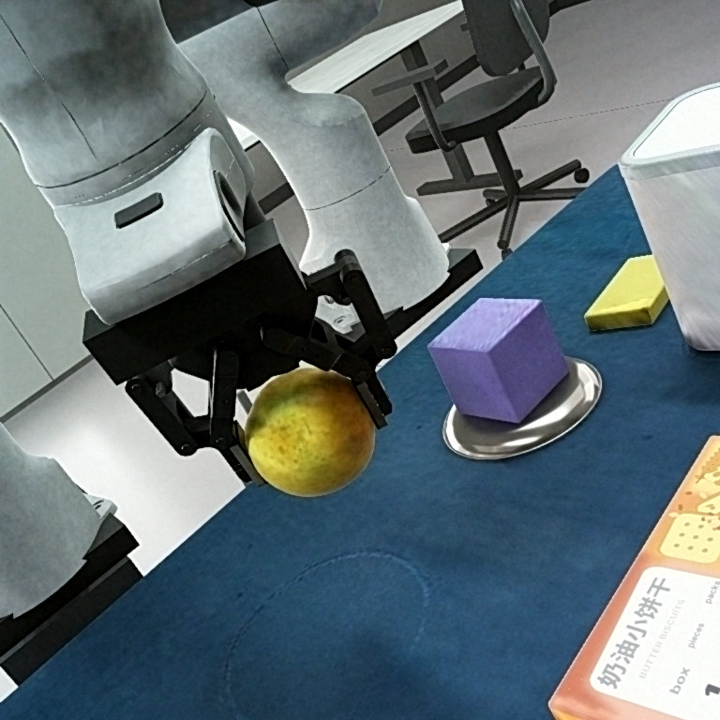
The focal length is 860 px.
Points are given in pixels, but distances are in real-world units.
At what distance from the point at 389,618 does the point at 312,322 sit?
0.779ft

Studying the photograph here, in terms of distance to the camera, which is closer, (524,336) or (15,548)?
(524,336)

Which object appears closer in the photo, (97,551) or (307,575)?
(307,575)

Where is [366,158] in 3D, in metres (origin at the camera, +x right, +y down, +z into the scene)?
(0.007, -0.215, 0.919)

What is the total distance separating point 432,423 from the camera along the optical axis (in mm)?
766

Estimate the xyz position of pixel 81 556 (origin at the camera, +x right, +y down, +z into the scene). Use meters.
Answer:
(-0.258, 0.181, 0.792)

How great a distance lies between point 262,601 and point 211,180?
406 mm

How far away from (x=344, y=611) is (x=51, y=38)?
0.42 meters

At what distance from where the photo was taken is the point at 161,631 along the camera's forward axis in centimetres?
68.1

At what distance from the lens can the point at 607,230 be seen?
37.43 inches

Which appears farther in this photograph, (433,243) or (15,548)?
(433,243)

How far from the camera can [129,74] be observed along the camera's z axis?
1.105 ft

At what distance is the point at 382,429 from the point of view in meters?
0.80

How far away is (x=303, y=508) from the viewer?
0.74m

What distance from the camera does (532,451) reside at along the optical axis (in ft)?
2.18

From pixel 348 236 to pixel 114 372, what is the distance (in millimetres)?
608

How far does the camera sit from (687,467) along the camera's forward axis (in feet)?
1.88
